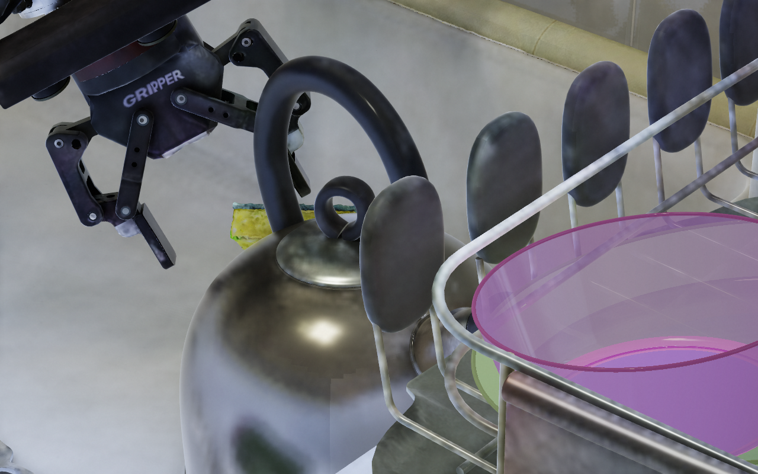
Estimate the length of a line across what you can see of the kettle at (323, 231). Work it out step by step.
True size ≈ 5.5 cm
Edges: (316, 284), (332, 178)
Size in pixels = sqrt((332 - 316)^2 + (284 - 178)^2) = 107 px
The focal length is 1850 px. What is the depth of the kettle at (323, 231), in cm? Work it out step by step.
Depth = focal length * true size / size in pixels = 1850 * 5.5 / 107 = 95.1 cm
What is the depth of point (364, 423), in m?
0.890
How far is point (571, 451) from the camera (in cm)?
57.2
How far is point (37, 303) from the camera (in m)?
1.163
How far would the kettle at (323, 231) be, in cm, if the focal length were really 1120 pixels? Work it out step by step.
Depth = focal length * true size / size in pixels = 1120 * 5.5 / 107 = 57.6 cm
